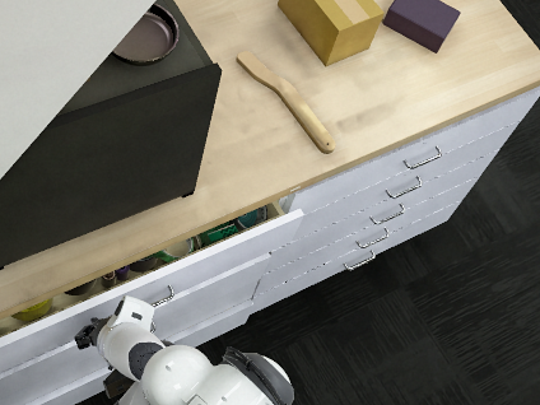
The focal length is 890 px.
Tell me if the small cardboard box at (330, 3) is nearer to the camera than 5.1ft. Answer yes or no.
Answer:
No.
Depth reading at the dark purple box at (433, 14)?
Answer:
The dark purple box at (433, 14) is at a depth of 7.2ft.
Along the viewing direction, how far away is the spot at (226, 57)?
Answer:
In camera coordinates, the spot at (226, 57) has a depth of 6.8ft.
Between the dark purple box at (433, 14) and the small cardboard box at (330, 3), how far is it?
Answer:
Measured in 3D, the distance from the small cardboard box at (330, 3) to the dark purple box at (433, 14) is 1.0ft.
